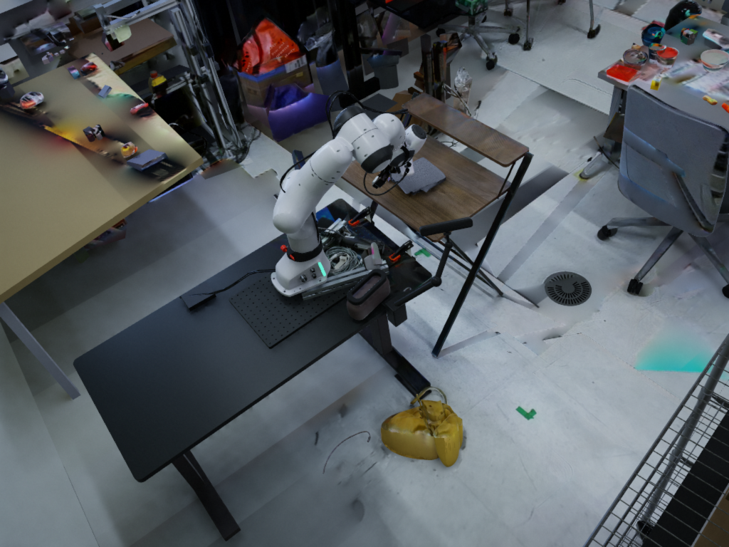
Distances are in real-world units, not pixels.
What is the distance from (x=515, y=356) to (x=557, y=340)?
0.211 metres

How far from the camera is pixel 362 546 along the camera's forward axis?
2.522m

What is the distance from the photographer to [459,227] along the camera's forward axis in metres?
2.166

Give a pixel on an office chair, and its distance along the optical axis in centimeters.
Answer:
[691,154], 256.1 centimeters

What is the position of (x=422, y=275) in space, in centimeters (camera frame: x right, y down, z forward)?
(21.5, 0.7, 244.6)

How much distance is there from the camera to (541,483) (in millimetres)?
2593

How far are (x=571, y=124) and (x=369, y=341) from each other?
1.976 metres

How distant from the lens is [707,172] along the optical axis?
2.573 meters

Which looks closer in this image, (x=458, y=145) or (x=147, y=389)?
(x=147, y=389)

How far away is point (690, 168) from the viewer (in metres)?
2.619

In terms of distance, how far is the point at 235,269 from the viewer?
260.0 centimetres

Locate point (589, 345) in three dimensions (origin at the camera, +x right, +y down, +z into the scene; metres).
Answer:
(1.013, 0.326, 2.983)

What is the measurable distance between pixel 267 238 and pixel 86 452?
1.438 m

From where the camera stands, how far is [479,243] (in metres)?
3.483

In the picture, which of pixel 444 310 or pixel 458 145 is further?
pixel 458 145

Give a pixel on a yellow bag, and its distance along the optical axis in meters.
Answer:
[428, 425], 2.685 meters

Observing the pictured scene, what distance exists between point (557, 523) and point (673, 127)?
1.566 meters

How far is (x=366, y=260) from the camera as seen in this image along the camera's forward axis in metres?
2.376

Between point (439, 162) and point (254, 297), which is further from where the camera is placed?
point (439, 162)
